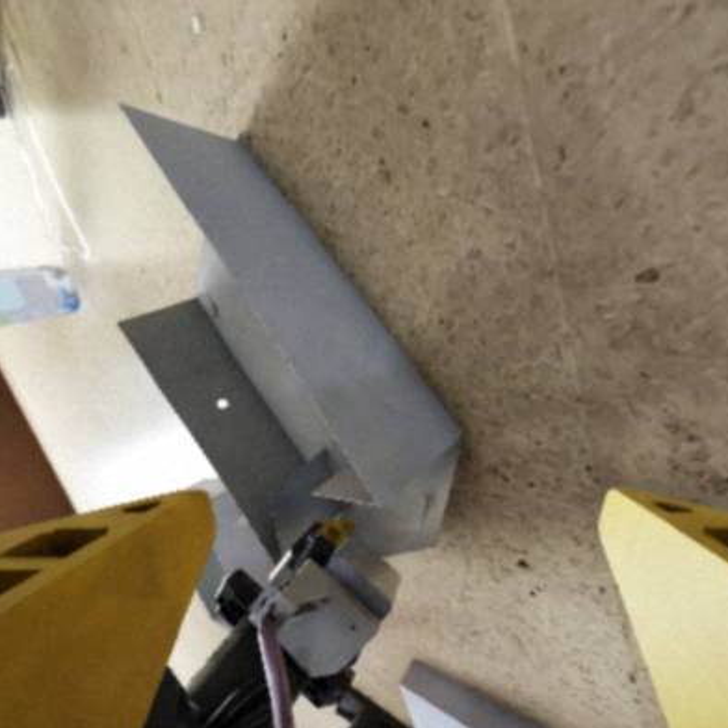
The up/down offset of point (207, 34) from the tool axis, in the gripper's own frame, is 6.6 inches up.
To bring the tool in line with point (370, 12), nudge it left.
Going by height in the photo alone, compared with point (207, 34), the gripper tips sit lower.
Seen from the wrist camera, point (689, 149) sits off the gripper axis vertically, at 3.3 inches up.
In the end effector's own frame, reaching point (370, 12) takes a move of 0.8 inches to the left, 6.0 inches up and 7.4 inches forward.
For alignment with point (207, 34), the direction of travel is left.
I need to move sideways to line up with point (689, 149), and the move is 4.1 inches to the right.
